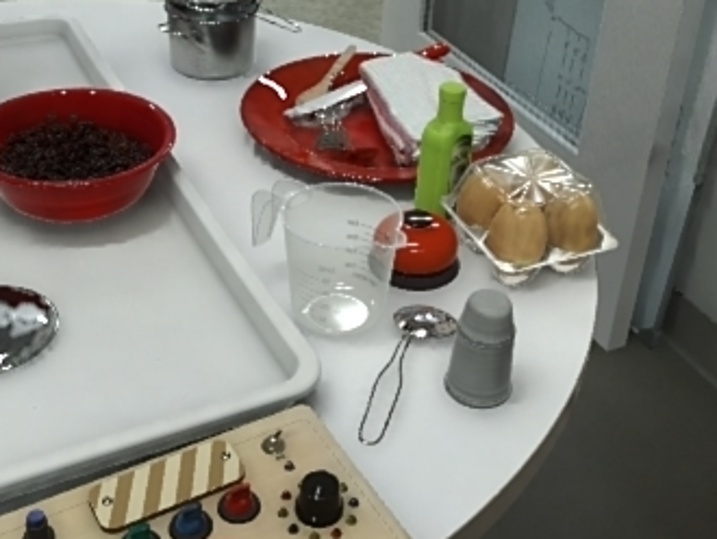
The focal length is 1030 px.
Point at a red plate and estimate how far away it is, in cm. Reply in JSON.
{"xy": [363, 127], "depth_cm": 98.2}
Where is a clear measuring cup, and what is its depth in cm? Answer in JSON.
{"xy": [359, 222], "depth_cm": 74.6}
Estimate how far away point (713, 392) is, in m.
1.80
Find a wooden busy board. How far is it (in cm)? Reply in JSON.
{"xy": [259, 529], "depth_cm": 54.0}
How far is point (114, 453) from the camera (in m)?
0.58
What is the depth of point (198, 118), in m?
0.98
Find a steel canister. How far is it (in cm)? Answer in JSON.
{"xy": [200, 55], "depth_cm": 103.5}
